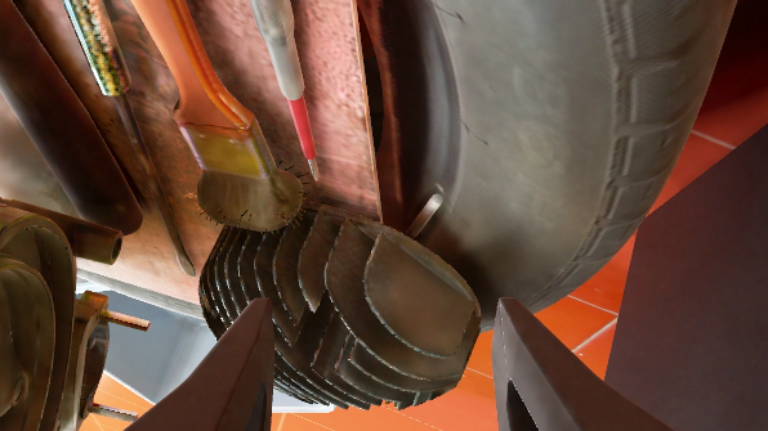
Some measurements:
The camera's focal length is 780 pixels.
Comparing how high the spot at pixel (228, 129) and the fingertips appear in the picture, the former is higher.
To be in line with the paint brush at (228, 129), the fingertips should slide 5.1 cm left.
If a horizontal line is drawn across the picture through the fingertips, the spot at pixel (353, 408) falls below it.
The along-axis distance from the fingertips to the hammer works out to 18.7 cm.
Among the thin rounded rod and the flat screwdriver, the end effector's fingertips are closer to the flat screwdriver.
